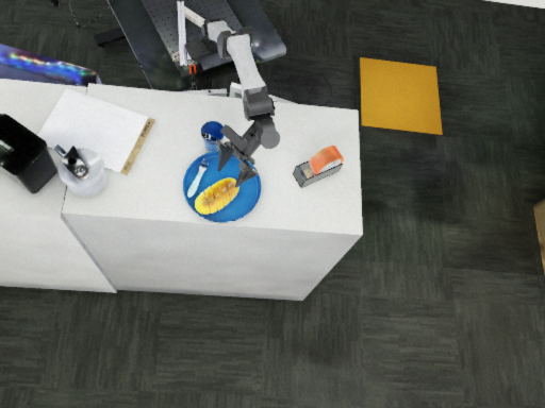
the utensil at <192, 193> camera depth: 155 centimetres
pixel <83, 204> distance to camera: 151 centimetres
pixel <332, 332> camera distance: 251 centimetres
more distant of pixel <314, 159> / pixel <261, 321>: Pixel <261, 321>
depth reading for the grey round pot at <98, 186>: 149 centimetres
